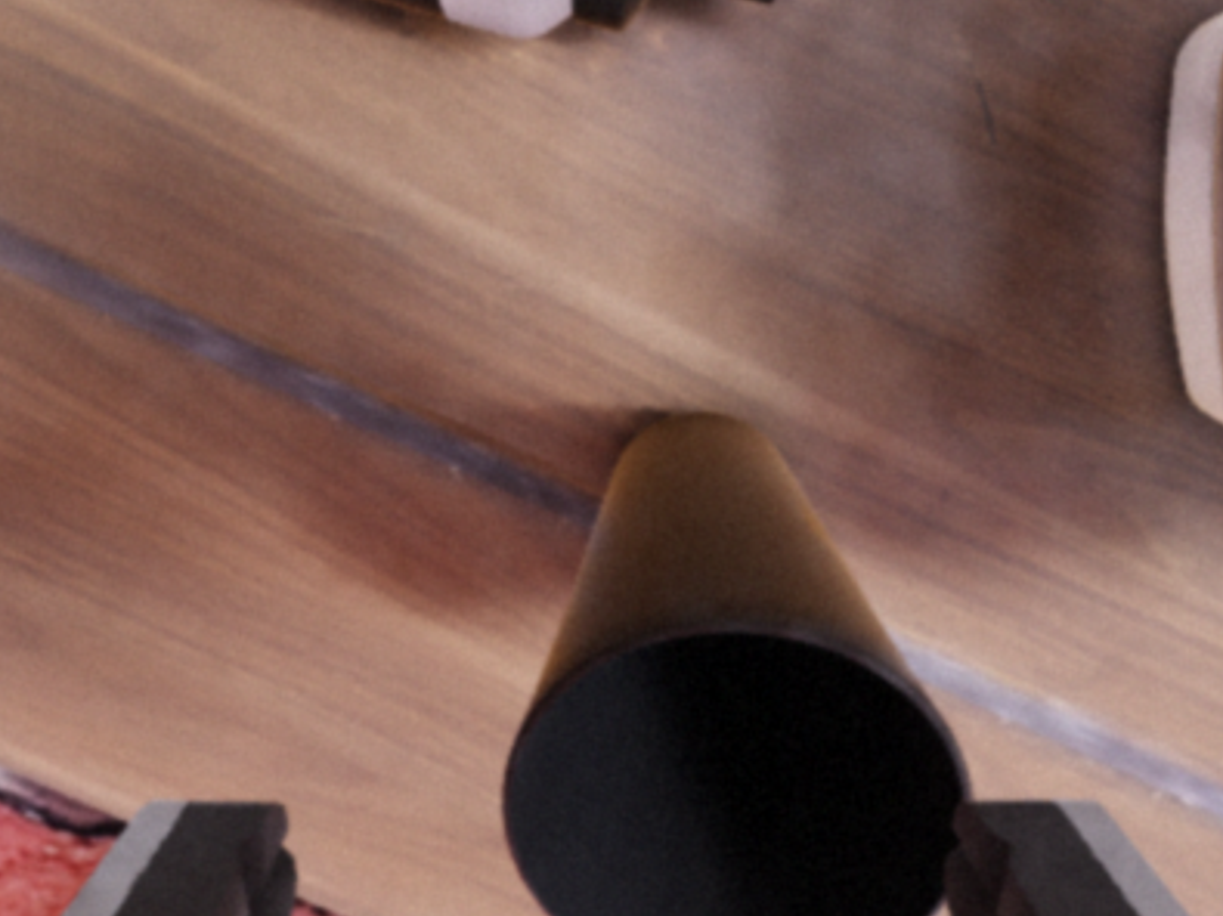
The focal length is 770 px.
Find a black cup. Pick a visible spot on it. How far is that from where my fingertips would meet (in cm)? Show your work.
Where the fingertips would meet: pixel (620, 833), depth ≈ 9.3 cm
Black cup: pixel (716, 660), depth ≈ 26.2 cm
Ahead = object depth − fingertip depth = 26.2 − 9.3 = 16.9 cm
Right of the fingertips ≈ 3.6 cm
Down from the fingertips ≈ 3.1 cm
Total distance = √(ahead² + right² + down²) = √(16.9² + 3.6² + 3.1²) = 17.6 cm
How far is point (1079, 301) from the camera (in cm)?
27.5
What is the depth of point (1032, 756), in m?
0.33
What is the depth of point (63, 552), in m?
0.34
